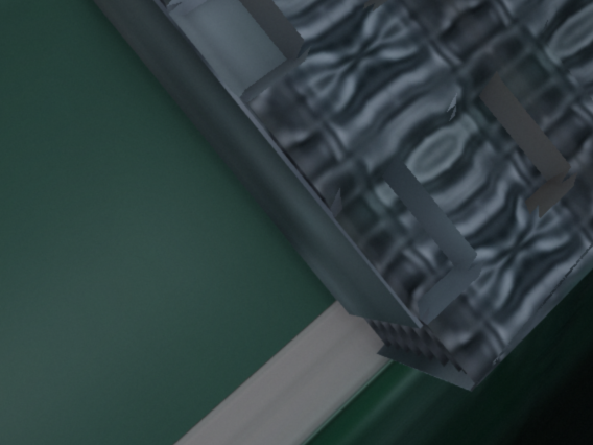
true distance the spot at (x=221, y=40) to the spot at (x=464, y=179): 116 mm.
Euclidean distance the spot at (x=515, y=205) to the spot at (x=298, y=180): 94 mm.
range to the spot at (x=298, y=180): 195 mm.
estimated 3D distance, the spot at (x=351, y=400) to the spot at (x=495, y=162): 164 mm.
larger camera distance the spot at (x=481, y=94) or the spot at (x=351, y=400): The spot at (x=351, y=400).
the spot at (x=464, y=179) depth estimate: 198 mm.
